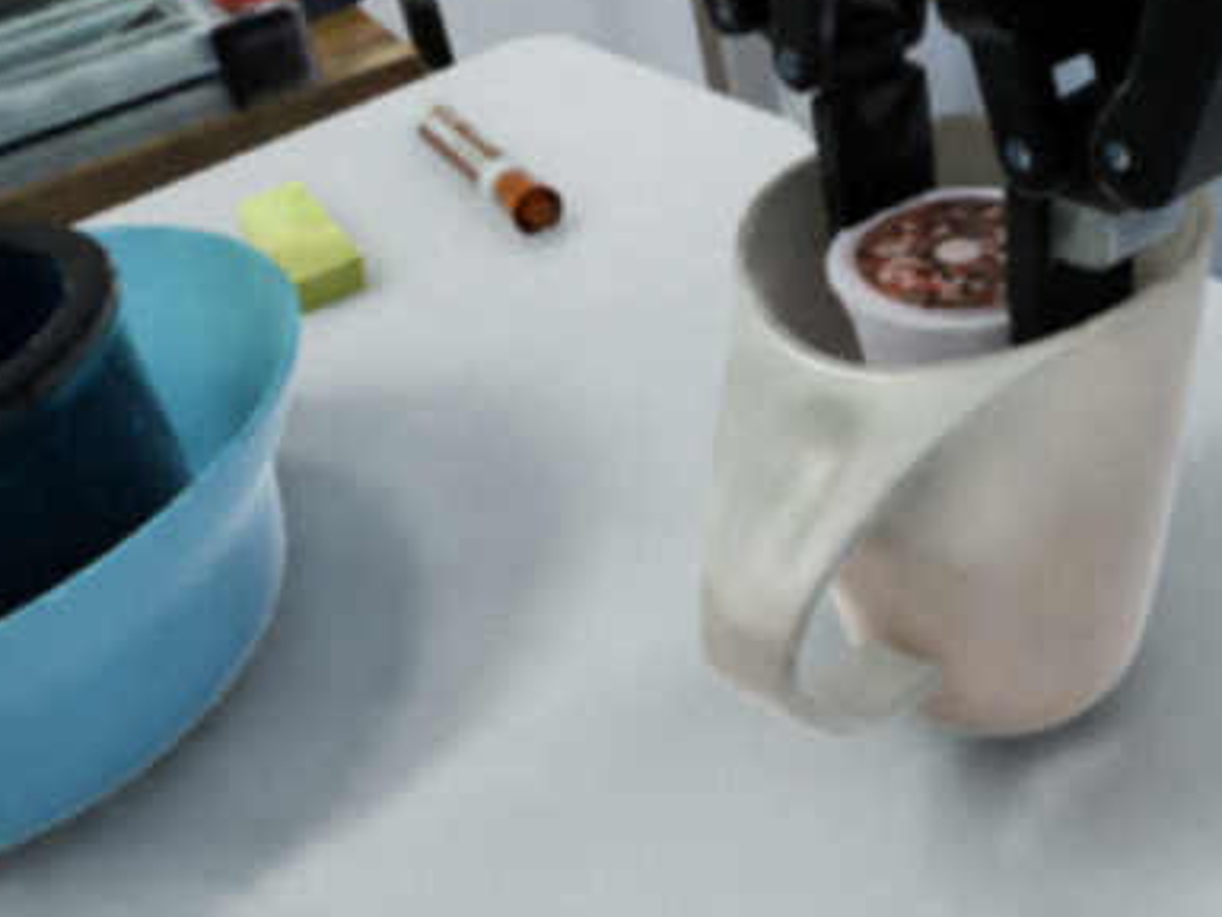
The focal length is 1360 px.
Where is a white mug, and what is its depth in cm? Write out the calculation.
Pixel: (1026, 491)
Opposite edges: (716, 429), (1177, 480)
Size in the image = sqrt((1177 - 716)^2 + (480 - 429)^2) = 464 px
True size ≈ 8.1 cm
Depth = focal length * true size / size in the image = 1360 * 8.1 / 464 = 23.7 cm
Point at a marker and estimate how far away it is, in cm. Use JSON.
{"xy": [472, 144], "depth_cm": 50.2}
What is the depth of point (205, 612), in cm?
29.2
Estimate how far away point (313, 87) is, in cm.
61.4
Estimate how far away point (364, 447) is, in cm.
38.2
